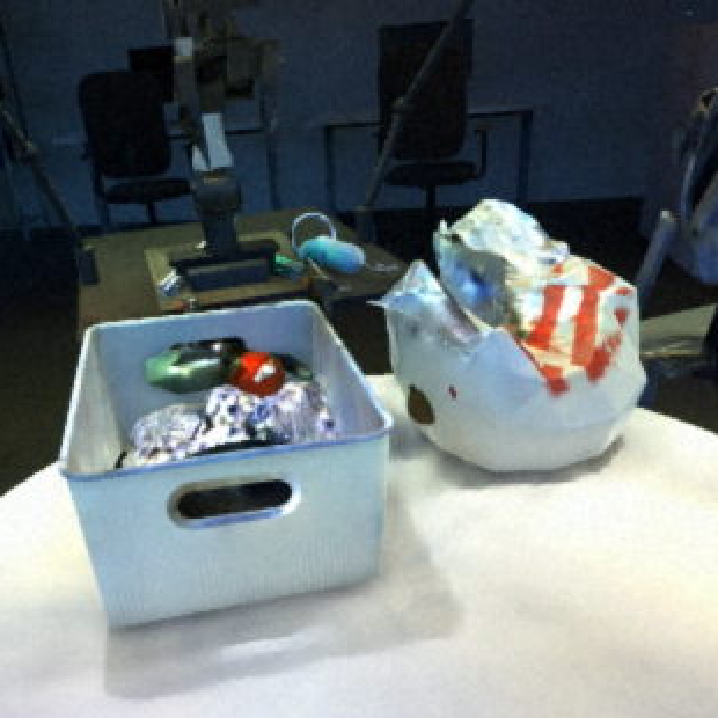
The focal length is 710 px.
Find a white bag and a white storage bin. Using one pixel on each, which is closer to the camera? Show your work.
White bag: pixel (540, 339), depth ≈ 83.0 cm
White storage bin: pixel (195, 557), depth ≈ 64.4 cm
Compare the depths: 64.4 < 83.0
Answer: white storage bin
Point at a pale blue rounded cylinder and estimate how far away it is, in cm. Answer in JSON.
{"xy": [339, 255], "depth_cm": 128.9}
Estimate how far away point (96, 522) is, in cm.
60.7
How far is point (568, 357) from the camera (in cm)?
80.5
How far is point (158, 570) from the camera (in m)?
0.64
